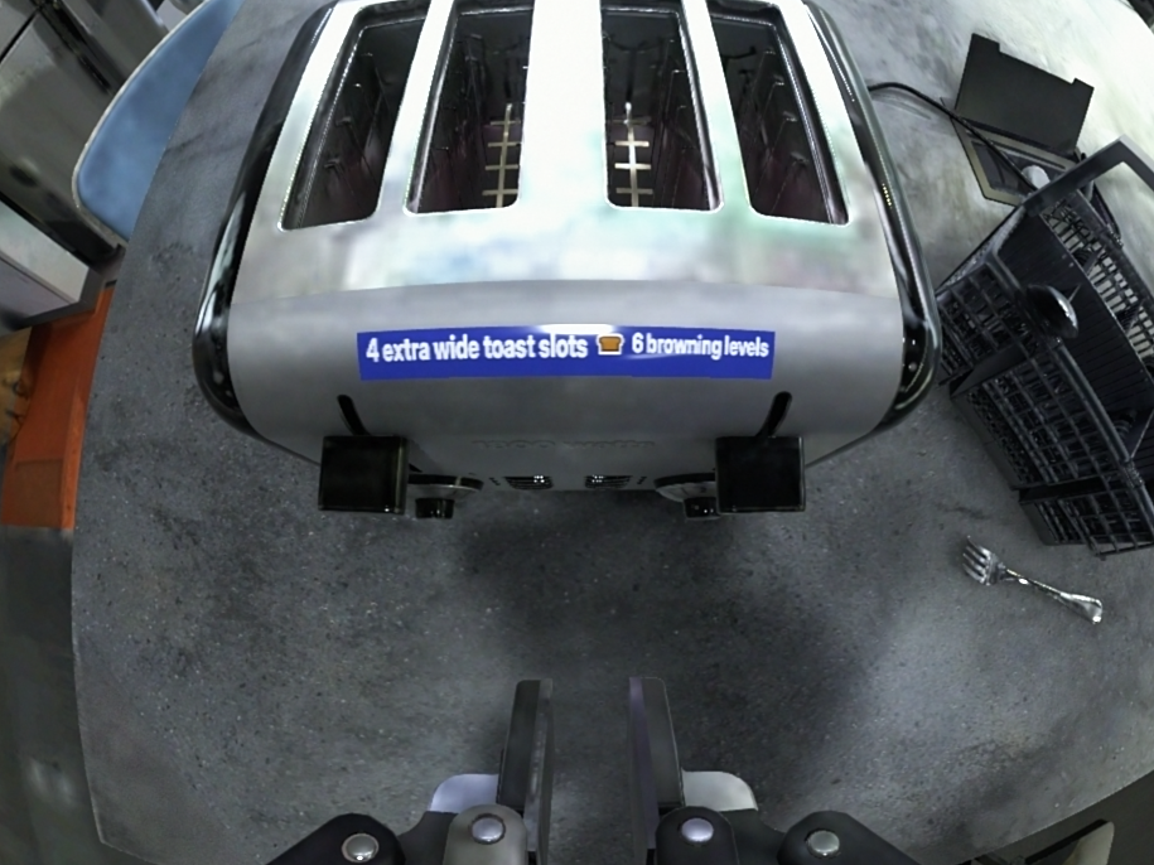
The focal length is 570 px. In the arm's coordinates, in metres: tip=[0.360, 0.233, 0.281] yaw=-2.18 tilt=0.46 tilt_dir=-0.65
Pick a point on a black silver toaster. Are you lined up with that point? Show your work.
Black silver toaster: pixel (455, 325)
Where the gripper would land: (582, 625)
Gap right in the image ≈ -0.039 m
Gap up in the image ≈ 0.102 m
Image right, in the arm's axes = (cos(yaw), sin(yaw)) = (cos(-2.18), sin(-2.18)) = (-0.572, -0.820)
Image up, in the arm's axes = (-sin(yaw), cos(yaw)) = (0.820, -0.572)
Move = gap right * image right + gap up * image up = -0.039 * (-0.572, -0.820) + 0.102 * (0.820, -0.572) = (0.106, -0.026) m
New position = tip + move = (0.360, 0.233) + (0.106, -0.026) = (0.466, 0.207) m
Length of the move = sqrt(0.106^2 + (-0.026)^2) = 0.109 m
Lined up (within 0.02 m)? 0.109 >= 0.02, so no
